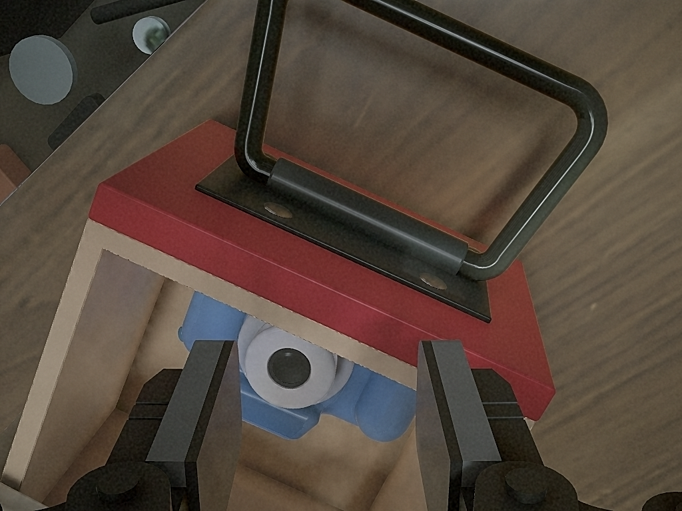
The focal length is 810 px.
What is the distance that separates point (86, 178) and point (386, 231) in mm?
123

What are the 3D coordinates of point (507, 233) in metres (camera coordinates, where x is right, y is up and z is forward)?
(0.045, 0.006, 0.218)

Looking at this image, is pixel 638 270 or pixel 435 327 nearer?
pixel 435 327

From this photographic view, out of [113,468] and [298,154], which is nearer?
[113,468]

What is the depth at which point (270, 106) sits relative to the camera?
10.35 inches

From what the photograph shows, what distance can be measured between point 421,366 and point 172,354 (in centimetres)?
17.4

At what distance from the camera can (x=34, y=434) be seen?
205mm

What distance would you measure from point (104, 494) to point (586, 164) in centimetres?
15.7

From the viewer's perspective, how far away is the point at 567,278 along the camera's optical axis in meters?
0.270

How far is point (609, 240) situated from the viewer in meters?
0.262

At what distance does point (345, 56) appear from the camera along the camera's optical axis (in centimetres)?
25.3

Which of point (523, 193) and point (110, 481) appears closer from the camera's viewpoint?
point (110, 481)

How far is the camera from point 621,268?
265mm

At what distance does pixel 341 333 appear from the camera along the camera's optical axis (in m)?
0.186

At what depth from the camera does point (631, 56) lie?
239mm

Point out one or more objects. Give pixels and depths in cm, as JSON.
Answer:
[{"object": "drawer", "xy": [242, 223], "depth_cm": 19.4}]

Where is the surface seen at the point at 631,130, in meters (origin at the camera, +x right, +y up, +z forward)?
(0.089, 0.038, 0.247)

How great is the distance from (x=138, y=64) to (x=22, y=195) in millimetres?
934
